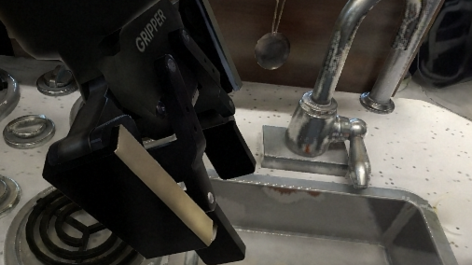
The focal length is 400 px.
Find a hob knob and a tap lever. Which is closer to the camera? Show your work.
Hob knob: pixel (62, 74), depth: about 49.9 cm
Tap lever: pixel (359, 129), depth: about 39.8 cm
Comparison: 39.8 < 49.9
Answer: tap lever
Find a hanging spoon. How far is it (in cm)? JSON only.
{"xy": [268, 48], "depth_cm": 44.0}
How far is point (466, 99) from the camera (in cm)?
156.6
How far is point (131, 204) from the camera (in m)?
0.13
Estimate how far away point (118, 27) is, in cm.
13.3
